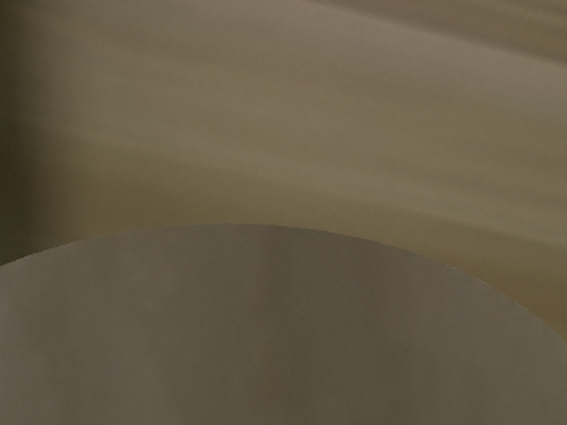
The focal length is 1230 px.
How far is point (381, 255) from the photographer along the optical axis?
0.308 feet

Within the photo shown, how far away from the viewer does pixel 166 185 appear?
0.347 meters

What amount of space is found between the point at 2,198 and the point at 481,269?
0.144 meters

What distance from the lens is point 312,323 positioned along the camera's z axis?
85mm

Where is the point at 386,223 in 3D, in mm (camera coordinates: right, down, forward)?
(30, 3, 357)

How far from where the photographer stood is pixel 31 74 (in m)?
0.317

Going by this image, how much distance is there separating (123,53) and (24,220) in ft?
0.247

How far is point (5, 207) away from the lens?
357 millimetres

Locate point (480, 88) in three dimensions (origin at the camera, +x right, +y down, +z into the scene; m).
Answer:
(0.050, -0.031, 0.316)

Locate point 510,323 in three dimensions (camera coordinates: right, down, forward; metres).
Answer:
(0.018, 0.009, 0.096)

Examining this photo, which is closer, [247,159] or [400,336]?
[400,336]

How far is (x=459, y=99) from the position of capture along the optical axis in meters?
0.319

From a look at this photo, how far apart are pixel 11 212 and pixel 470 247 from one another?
13.5cm

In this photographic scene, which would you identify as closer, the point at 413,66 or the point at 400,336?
the point at 400,336

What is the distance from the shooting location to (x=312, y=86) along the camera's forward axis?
31.8cm

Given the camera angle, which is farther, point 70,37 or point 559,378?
point 70,37

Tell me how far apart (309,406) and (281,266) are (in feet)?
0.047

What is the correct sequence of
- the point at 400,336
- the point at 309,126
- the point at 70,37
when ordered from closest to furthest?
the point at 400,336 → the point at 70,37 → the point at 309,126

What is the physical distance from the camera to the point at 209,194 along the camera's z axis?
350mm

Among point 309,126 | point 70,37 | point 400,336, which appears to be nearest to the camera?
point 400,336

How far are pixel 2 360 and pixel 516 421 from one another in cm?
3.6

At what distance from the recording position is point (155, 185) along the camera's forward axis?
34.8 centimetres
